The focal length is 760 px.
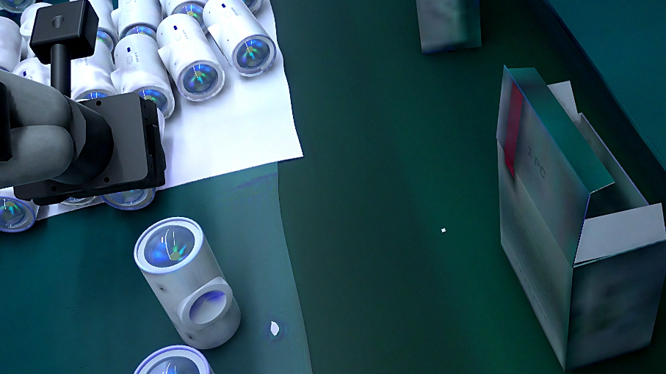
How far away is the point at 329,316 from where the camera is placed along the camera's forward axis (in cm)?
55.9

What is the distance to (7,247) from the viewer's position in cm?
66.8

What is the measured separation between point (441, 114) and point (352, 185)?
11.1cm

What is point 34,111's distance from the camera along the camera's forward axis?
47.8 cm

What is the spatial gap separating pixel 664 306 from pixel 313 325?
24.2cm

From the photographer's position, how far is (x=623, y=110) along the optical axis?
64.7cm

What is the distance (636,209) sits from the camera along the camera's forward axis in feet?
1.287

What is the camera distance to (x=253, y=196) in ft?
2.149

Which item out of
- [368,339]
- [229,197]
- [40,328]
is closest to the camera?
[368,339]

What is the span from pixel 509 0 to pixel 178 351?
0.522 m

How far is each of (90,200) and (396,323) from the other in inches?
12.16

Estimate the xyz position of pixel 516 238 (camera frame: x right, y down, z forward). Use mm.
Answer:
(125, 35, 519)

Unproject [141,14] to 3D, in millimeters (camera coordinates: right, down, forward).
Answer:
(-203, -183, 803)

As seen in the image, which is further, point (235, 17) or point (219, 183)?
point (235, 17)

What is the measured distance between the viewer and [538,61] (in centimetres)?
71.1

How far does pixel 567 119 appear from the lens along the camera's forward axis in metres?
0.415

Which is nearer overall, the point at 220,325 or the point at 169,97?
the point at 220,325
